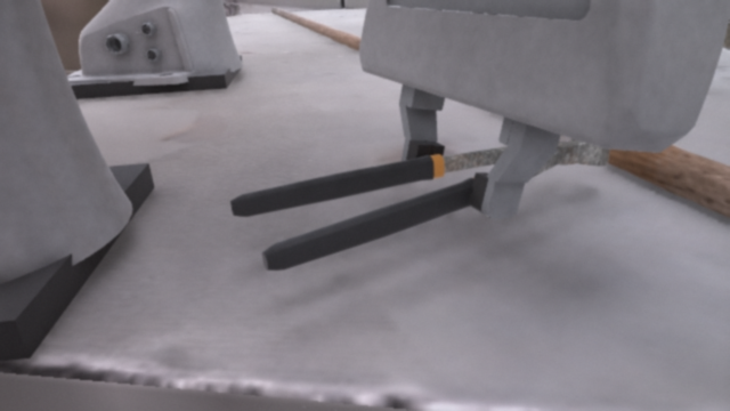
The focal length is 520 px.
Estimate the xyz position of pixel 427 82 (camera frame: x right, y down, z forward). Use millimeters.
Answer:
(31, -61, 259)

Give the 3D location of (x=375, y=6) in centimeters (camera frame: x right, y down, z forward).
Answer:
(0.6, -11.7, 30.4)

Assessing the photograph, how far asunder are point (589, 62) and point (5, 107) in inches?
8.80

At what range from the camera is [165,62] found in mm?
646

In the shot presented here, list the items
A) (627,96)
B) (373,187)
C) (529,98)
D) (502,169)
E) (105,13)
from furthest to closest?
1. (105,13)
2. (373,187)
3. (502,169)
4. (529,98)
5. (627,96)

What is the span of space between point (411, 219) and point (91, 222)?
149 millimetres

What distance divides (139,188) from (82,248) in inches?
3.57

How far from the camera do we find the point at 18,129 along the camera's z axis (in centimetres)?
21.5

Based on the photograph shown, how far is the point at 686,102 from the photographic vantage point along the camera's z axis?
6.73 inches

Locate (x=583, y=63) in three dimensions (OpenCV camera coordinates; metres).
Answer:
(0.074, -0.048, 0.177)

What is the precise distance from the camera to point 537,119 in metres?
0.196

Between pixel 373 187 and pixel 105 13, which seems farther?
pixel 105 13

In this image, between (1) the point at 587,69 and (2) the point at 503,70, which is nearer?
(1) the point at 587,69

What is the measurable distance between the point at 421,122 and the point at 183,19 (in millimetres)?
455

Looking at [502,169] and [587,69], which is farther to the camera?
[502,169]

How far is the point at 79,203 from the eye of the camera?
23.9 cm

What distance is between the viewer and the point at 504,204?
23.6cm

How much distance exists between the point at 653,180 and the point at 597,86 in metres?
0.166

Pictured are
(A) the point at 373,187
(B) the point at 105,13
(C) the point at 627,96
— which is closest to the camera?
(C) the point at 627,96

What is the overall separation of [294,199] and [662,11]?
170mm

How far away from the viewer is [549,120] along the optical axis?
0.625 feet

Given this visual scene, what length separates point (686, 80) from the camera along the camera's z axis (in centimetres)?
16.7

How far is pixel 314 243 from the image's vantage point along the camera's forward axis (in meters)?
0.208
